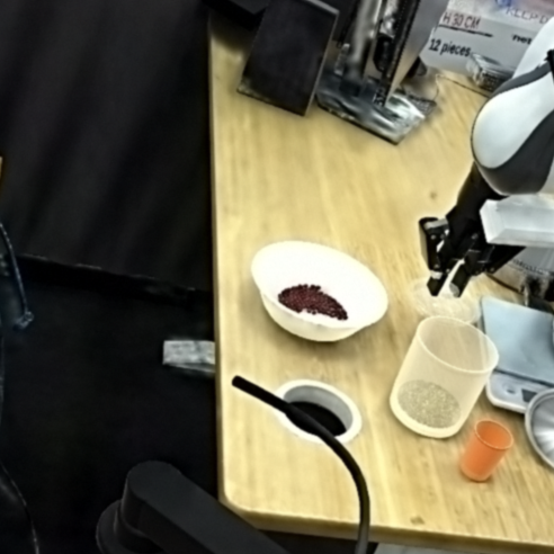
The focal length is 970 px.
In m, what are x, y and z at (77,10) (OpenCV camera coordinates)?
(-0.383, -0.514, 1.947)

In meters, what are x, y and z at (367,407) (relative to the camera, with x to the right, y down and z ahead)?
(0.095, 0.137, 1.013)

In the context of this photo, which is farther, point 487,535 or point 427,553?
point 427,553

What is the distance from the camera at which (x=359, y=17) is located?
1604mm

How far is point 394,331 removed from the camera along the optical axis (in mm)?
1141

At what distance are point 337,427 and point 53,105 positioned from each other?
90.1 centimetres

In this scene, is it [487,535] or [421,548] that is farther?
[421,548]

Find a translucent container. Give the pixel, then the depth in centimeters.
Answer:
(450, 359), 104.0 centimeters

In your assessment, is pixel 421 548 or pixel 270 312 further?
pixel 270 312

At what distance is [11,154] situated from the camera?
6.899 ft

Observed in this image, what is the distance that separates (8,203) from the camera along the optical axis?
7.108 ft

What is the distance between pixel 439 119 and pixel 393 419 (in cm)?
84.9

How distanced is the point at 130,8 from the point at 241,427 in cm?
123.2

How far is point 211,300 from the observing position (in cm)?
238.4

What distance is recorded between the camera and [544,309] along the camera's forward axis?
126.0 centimetres

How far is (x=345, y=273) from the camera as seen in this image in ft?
3.78

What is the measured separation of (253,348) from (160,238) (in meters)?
1.25

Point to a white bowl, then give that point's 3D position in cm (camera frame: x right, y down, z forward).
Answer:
(306, 258), at (3.6, -2.2, 115.2)

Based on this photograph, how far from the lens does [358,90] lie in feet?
5.46
